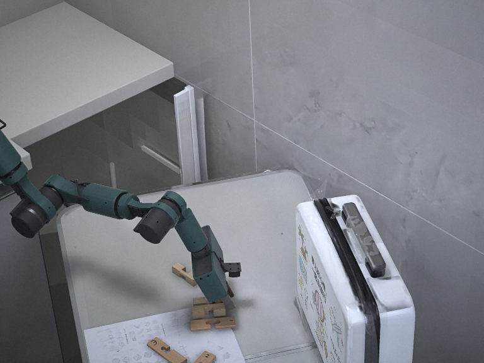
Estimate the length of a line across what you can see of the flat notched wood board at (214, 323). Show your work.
Actual size ≈ 9.2 cm
Endpoints: (190, 326), (235, 322)
Apparent size = √((235 − 190)² + (326 − 322)²) = 45 px
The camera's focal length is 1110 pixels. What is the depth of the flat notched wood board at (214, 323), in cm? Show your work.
Distance = focal length × actual size / apparent size = 1110 × 9.2 / 45 = 226.9 cm
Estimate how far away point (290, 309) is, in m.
2.335
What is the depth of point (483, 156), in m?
2.214
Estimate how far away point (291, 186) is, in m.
2.686
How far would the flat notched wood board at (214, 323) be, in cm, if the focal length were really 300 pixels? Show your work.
Distance = focal length × actual size / apparent size = 300 × 9.2 / 45 = 61.3 cm
